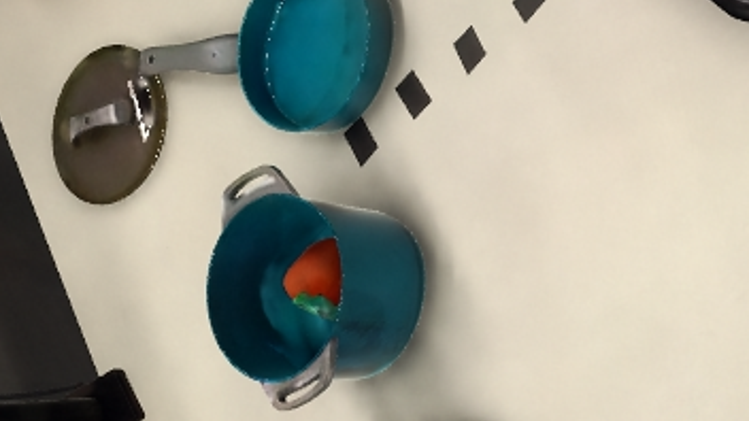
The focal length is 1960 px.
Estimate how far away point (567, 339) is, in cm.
114.9
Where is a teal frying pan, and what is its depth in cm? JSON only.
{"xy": [288, 43], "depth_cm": 129.6}
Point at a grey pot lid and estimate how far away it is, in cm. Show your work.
Location: (94, 103)
Endpoints: (99, 203), (119, 44)
Apparent size = √((119 - 99)² + (203 - 44)²) = 160 px
True size ≈ 11.3 cm
Depth = focal length × true size / apparent size = 1960 × 11.3 / 160 = 138.4 cm
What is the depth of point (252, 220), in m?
1.213
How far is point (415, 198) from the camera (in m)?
1.224
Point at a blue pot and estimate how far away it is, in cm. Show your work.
Location: (254, 241)
Endpoints: (210, 259), (407, 344)
Apparent size = √((407 - 210)² + (344 - 259)²) = 215 px
True size ≈ 13.3 cm
Depth = focal length × true size / apparent size = 1960 × 13.3 / 215 = 121.2 cm
